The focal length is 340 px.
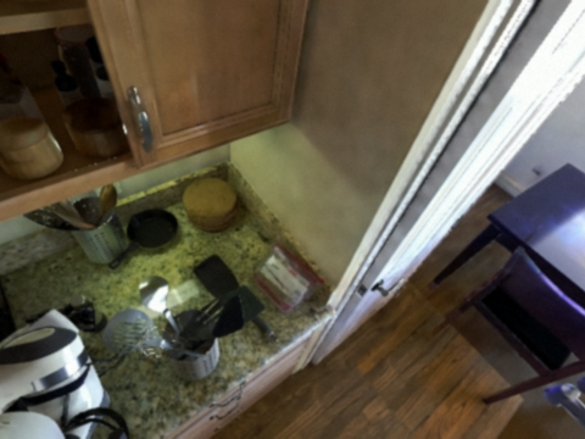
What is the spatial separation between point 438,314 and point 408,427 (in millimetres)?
701

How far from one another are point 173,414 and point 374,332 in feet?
4.62

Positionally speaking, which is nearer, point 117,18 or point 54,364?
point 117,18

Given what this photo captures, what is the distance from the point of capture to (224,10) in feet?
1.73

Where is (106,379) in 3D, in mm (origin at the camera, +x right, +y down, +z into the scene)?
(-468, 404, 856)

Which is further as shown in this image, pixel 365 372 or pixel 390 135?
pixel 365 372

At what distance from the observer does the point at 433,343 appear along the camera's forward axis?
2.00 meters

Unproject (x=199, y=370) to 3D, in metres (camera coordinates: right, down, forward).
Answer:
(-0.224, 0.362, 0.814)

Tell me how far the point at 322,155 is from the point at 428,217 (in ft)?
1.10

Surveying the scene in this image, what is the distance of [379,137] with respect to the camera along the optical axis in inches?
24.43

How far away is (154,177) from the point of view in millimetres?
1098

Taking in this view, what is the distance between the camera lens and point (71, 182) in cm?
58.6

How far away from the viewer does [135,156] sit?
0.61 m

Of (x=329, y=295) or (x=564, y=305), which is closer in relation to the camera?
(x=329, y=295)

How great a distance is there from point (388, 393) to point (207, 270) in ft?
4.32

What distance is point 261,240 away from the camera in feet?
3.86

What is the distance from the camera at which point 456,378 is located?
6.186 feet
